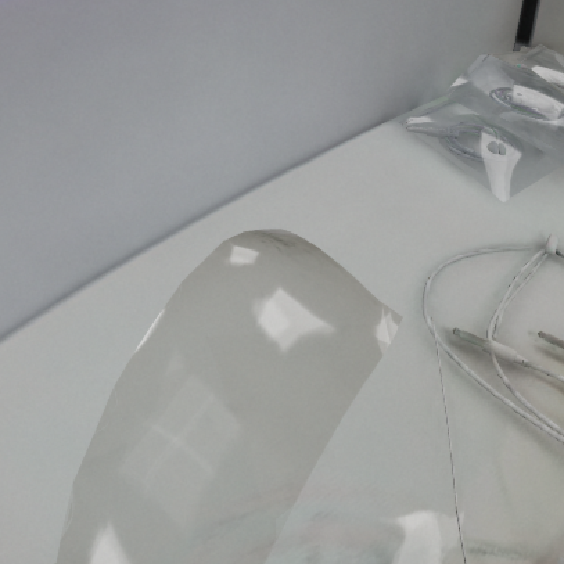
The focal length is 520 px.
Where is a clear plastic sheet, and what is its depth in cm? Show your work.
Pixel: (269, 340)
Edges: (116, 382), (304, 486)
Apparent size = sqrt((304 - 116)^2 + (486 - 382)^2) = 215 px
True size ≈ 6.3 cm
Distance from the camera = focal length * true size / apparent size = 520 * 6.3 / 215 = 15.2 cm
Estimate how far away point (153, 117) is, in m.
0.20
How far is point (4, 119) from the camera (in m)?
0.15
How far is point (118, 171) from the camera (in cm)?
20.0
